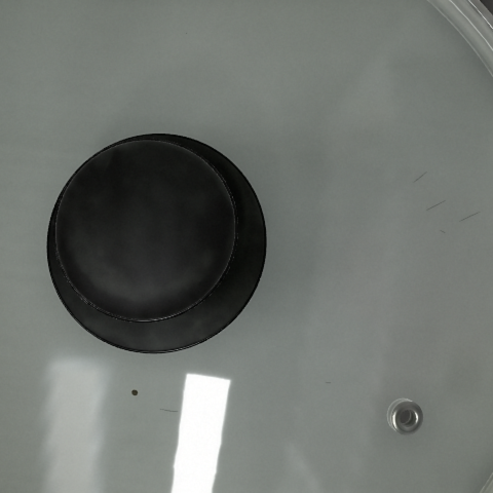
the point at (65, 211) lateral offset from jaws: left 4.1 centimeters
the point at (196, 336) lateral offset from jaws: left 1.1 centimeters
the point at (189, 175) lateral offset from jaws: left 1.1 centimeters
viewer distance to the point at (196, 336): 20.7 centimeters
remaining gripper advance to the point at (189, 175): 9.7 centimeters
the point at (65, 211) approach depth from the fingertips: 9.2 centimeters
